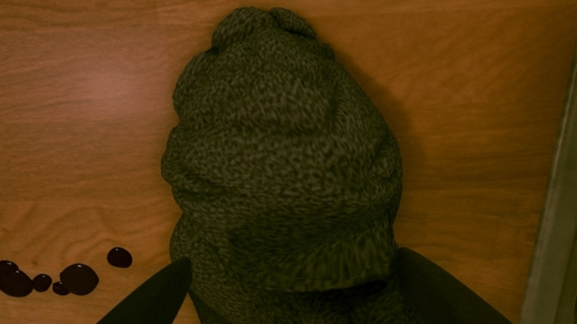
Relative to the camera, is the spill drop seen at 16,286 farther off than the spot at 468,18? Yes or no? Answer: yes
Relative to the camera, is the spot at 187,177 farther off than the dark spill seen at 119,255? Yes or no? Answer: no
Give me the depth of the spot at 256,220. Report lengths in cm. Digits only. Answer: 15.8
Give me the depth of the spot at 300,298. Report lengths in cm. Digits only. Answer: 16.2
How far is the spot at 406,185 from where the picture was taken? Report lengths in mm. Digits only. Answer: 206
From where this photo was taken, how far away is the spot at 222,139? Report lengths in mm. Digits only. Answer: 157
